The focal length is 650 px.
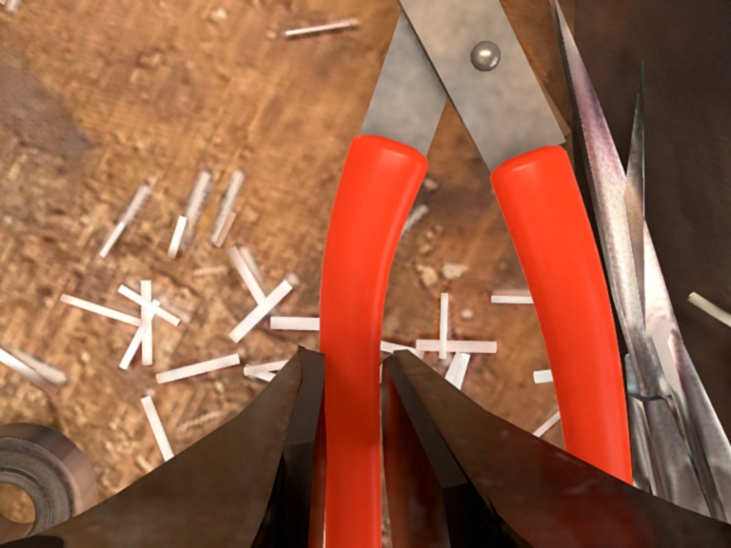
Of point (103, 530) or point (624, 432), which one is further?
point (624, 432)

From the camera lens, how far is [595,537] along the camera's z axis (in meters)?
0.04

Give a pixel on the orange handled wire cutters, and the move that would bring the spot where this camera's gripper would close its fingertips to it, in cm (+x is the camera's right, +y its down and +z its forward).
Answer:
(483, 91), offset (2.1, -4.1, -0.4)

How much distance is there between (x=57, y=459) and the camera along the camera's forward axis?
0.14m

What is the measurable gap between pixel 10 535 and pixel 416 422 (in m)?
0.12

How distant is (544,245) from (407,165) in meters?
0.03

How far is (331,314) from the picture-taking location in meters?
0.11

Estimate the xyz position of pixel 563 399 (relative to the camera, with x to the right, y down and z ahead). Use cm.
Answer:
(3.3, 2.1, 10.9)

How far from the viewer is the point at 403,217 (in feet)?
0.35

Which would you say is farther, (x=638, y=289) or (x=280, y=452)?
(x=638, y=289)

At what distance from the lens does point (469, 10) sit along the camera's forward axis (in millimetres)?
103

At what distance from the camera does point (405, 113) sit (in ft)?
0.35

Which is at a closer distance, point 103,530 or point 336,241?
point 103,530

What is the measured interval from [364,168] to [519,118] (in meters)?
0.03

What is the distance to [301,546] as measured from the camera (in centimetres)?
5.2

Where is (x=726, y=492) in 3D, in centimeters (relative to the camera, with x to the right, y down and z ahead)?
(7.5, 4.6, 14.1)

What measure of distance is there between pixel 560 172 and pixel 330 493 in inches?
2.59

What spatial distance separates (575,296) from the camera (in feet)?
0.35
